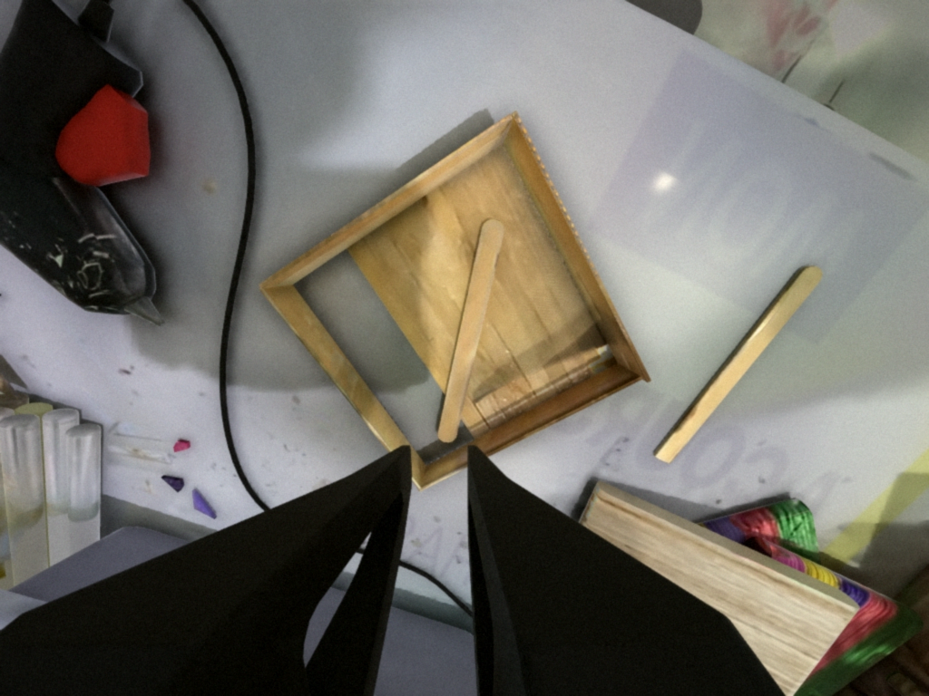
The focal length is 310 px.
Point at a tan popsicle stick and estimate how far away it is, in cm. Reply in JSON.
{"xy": [455, 401], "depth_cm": 14.2}
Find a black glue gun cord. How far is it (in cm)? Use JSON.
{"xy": [234, 457], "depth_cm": 15.6}
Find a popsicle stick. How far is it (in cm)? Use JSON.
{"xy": [702, 412], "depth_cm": 14.3}
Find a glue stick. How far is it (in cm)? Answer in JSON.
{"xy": [29, 468], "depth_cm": 14.3}
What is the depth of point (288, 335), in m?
0.139
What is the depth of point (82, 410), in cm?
15.3
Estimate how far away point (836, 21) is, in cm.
67.6
